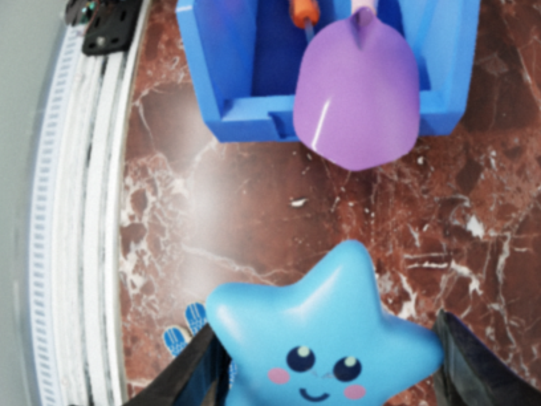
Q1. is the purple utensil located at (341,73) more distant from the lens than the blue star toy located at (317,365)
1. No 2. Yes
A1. 2

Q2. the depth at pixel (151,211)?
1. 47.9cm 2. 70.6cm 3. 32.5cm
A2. 3

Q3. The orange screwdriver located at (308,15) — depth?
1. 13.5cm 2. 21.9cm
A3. 2

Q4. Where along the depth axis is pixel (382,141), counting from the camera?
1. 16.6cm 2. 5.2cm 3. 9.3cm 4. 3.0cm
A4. 1

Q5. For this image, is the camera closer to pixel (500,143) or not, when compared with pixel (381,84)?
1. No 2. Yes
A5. 1

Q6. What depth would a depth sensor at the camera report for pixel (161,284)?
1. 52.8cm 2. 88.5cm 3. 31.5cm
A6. 3

